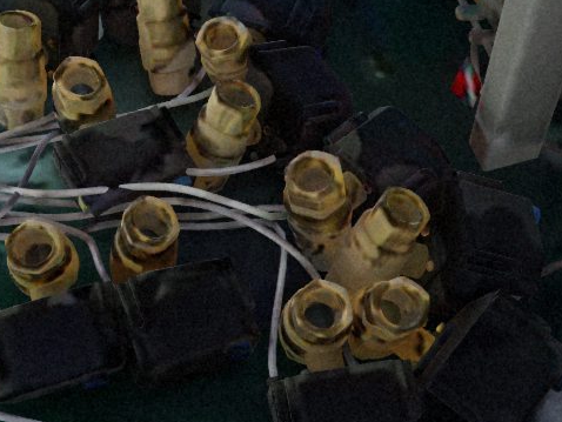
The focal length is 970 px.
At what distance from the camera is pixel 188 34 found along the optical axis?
23.67 inches

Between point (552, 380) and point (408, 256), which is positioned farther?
point (408, 256)

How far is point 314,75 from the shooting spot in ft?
1.837

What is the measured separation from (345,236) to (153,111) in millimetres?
128

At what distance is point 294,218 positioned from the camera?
0.507 metres

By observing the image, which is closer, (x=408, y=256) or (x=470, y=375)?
(x=470, y=375)

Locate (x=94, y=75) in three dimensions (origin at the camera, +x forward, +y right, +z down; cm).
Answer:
(55.9, -10.7, -7.7)

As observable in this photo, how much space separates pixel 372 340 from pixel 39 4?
0.293 metres

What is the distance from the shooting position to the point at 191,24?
639 mm

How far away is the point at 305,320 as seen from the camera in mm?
454

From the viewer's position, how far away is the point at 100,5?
61.1 cm

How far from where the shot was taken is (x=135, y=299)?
1.507ft

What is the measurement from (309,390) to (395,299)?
2.68 inches

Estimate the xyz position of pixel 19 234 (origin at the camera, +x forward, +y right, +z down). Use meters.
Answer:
(0.477, -0.129, 0.012)

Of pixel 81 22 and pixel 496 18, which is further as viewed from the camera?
pixel 496 18

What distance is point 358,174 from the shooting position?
1.707 ft
